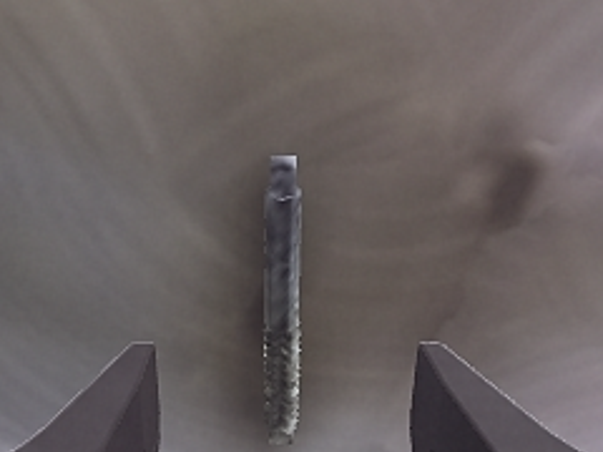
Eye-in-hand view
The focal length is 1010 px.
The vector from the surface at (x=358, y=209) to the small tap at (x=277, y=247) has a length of 0.5 inches.
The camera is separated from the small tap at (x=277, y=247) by 5.7 inches.
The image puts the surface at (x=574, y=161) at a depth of 5.8 inches.
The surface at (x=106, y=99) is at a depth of 5.5 inches.
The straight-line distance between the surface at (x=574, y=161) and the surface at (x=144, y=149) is 2.4 inches.
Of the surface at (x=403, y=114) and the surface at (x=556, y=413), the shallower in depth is the surface at (x=403, y=114).
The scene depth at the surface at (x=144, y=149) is 5.7 inches.
